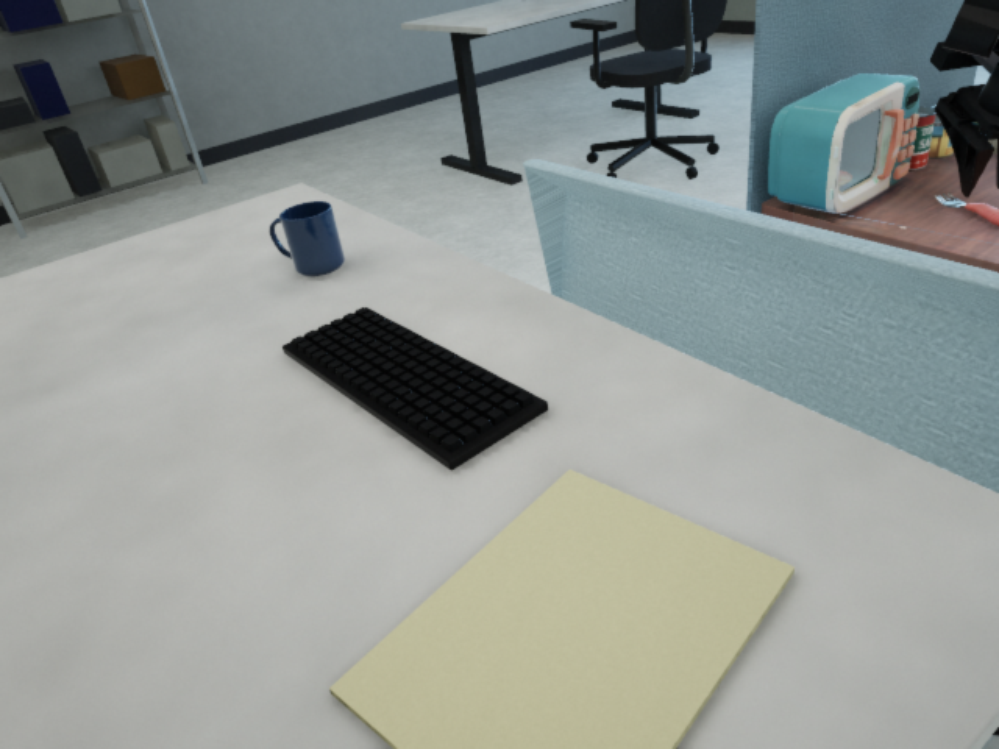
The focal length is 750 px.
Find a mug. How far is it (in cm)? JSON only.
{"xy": [306, 227], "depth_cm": 111.7}
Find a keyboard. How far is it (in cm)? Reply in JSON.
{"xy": [425, 389], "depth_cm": 80.9}
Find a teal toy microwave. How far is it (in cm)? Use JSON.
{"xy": [857, 114], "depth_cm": 98.5}
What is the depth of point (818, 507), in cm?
61.4
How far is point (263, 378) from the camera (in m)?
0.916
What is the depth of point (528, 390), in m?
0.816
